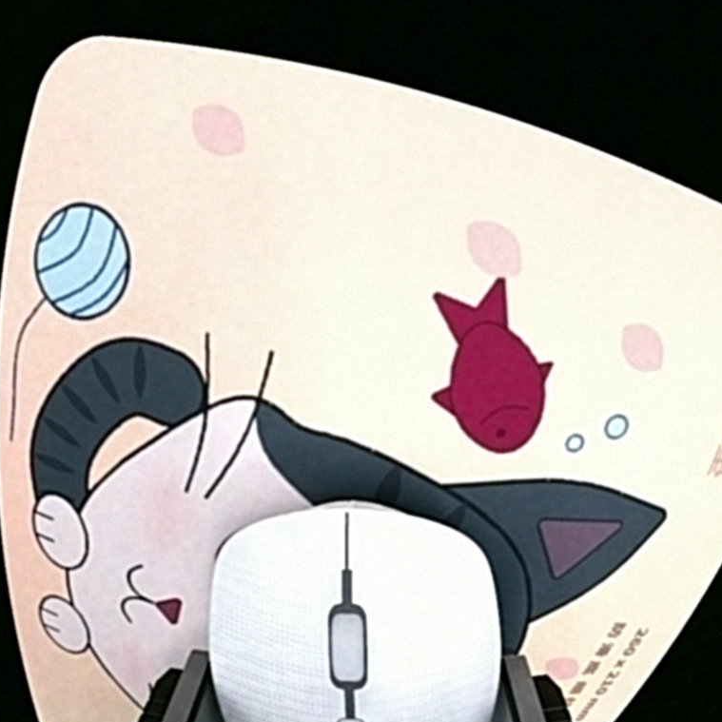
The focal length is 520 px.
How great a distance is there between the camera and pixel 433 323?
0.346 ft

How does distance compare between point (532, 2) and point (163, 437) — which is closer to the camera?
point (532, 2)

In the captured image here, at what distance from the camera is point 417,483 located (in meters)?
0.12

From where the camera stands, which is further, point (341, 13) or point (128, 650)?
point (128, 650)

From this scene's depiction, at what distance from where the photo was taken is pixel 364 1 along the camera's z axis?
9.1cm

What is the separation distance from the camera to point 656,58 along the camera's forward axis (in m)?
0.09

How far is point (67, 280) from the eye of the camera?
10.6 centimetres

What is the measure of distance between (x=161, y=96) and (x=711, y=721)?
0.29 metres

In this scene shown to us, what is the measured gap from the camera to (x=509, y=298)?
0.340 feet

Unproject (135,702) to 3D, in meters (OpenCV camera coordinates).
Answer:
(-0.078, 0.119, 0.142)

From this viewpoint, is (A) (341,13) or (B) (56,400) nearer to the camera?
(A) (341,13)

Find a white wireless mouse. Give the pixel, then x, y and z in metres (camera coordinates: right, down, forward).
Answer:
[354,695], at (-0.002, 0.064, 0.085)

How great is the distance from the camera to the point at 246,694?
9.1cm

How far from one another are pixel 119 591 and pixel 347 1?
0.525ft

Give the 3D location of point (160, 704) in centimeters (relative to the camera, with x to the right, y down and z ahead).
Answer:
(-4.4, 7.5, 9.0)

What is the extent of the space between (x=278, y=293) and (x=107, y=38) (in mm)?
72

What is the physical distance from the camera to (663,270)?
0.330 ft
